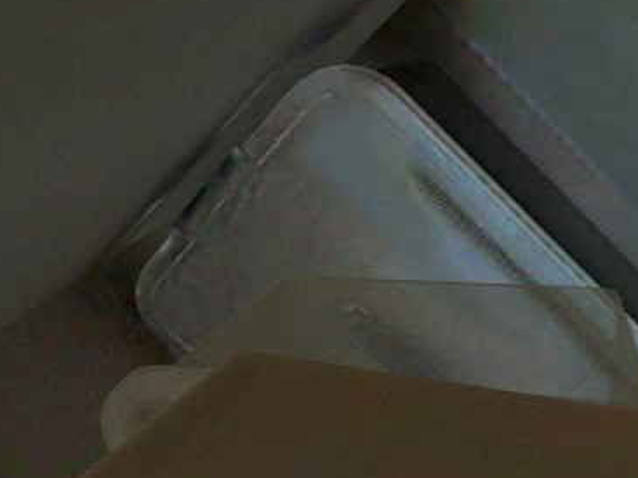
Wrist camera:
Q1. how far apart the surface at (x=477, y=388) and the surface at (x=505, y=230)
(1) 15 in
(2) 9 in
A1. (2)

Q2. Calculate the distance from the surface at (x=588, y=230) to the surface at (x=324, y=106).
(1) 23 in
(2) 7 in
(3) 13 in
(4) 42 in
A2. (3)

Q3. Of the surface at (x=279, y=360) and the surface at (x=145, y=466), which sits deeper in the scene?
(1) the surface at (x=279, y=360)
(2) the surface at (x=145, y=466)
A3. (1)

Q4. Has the surface at (x=588, y=230) got more than 30 in of space between it and the camera?
(1) Yes
(2) No
A4. (2)

Q5. What margin of depth does the surface at (x=456, y=134) have over the surface at (x=477, y=388)?
(1) 19 in
(2) 6 in
(3) 10 in
(4) 3 in
A5. (3)

Q6. I'd like the distance from the camera to the surface at (x=324, y=106).
(1) 17 in
(2) 32 in
(3) 9 in
(4) 5 in
A6. (1)

Q7. Estimate how far the surface at (x=456, y=134) lies from the surface at (x=279, y=360) in the physical scene.
(1) 4 in
(2) 21 in
(3) 7 in
(4) 12 in
A7. (4)

